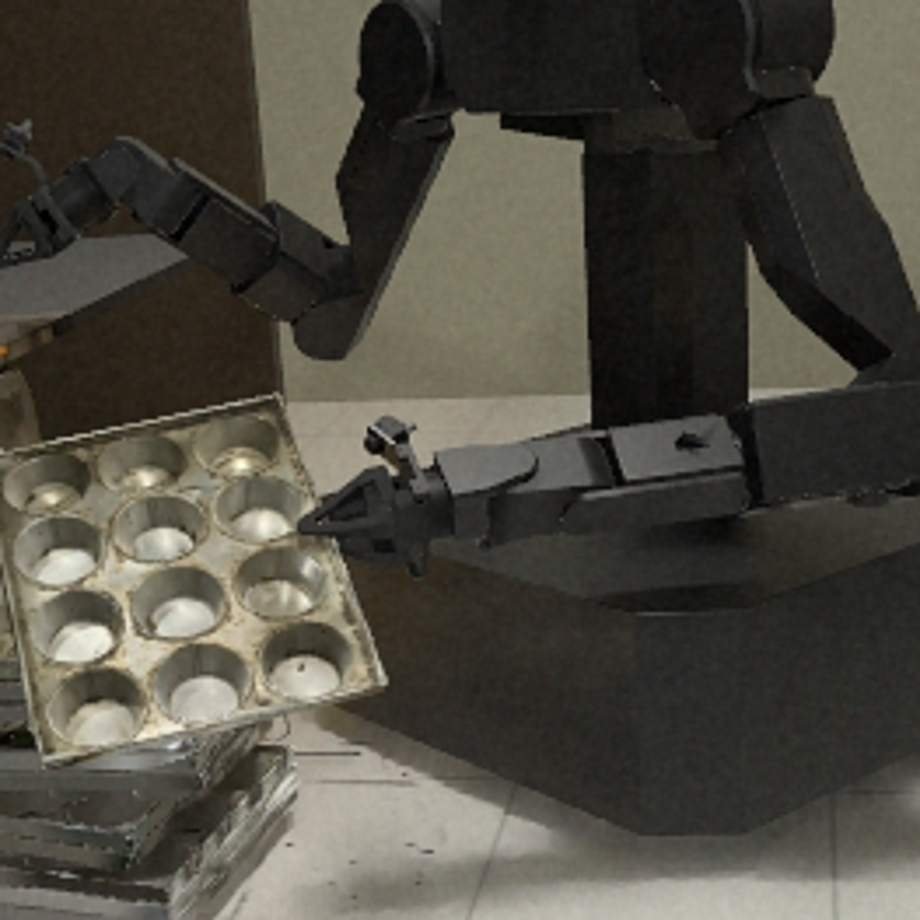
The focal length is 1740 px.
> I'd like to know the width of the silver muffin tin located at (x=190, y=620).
Approx. 1ft.
